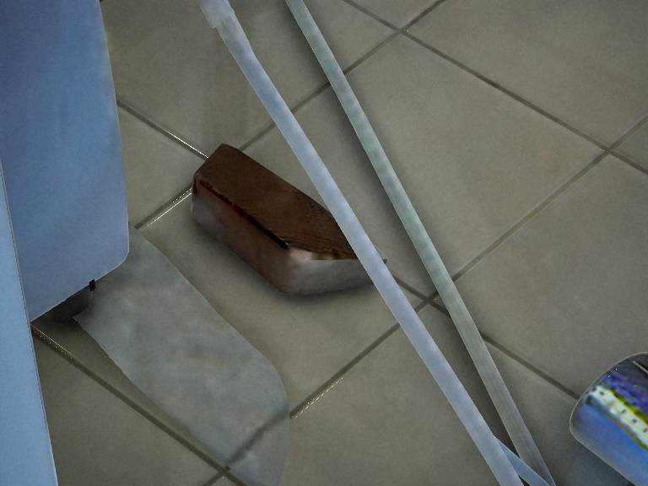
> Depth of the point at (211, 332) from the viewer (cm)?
It's 83.3 cm away.
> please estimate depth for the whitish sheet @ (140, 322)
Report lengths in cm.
Depth: 83.7 cm.
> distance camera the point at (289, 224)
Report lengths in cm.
It's about 84.9 cm away.
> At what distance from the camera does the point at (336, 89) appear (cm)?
Roughly 92.7 cm.
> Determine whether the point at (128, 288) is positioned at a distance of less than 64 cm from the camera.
No
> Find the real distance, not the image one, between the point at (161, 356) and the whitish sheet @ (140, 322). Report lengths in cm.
About 1.7 cm apart.
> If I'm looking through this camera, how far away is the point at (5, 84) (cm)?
Roughly 74.3 cm from the viewpoint.
